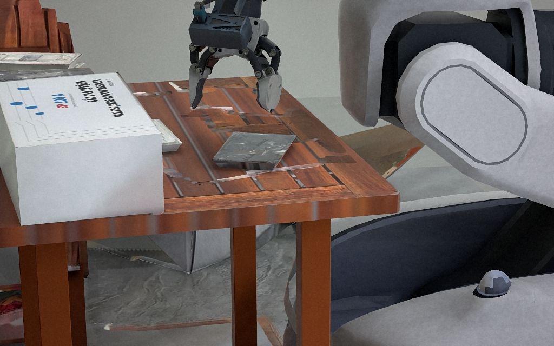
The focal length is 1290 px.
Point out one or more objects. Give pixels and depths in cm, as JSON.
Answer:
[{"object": "white circuit breaker box", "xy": [97, 172], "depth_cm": 134.9}]

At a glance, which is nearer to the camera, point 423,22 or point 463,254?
point 423,22

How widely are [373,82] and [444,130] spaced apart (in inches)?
4.51

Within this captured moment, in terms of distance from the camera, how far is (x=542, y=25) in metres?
1.73

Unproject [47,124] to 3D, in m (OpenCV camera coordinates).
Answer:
(-0.249, -0.053, 1.398)

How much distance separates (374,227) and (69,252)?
63.2cm

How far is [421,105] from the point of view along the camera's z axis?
1621mm

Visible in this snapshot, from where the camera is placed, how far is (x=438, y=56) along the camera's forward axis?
63.58 inches

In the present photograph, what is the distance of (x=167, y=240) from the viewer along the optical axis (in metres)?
2.72

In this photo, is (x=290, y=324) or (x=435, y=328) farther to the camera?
(x=290, y=324)

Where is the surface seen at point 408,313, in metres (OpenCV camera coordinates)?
(0.170, 0.181, 1.660)

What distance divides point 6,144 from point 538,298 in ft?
2.27

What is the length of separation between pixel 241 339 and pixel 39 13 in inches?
29.60

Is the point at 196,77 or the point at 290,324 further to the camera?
the point at 290,324

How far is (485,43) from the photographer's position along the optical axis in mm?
1671

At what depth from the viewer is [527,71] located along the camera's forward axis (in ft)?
5.57

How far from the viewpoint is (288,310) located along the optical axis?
1.87 meters

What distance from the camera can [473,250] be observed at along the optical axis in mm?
1998
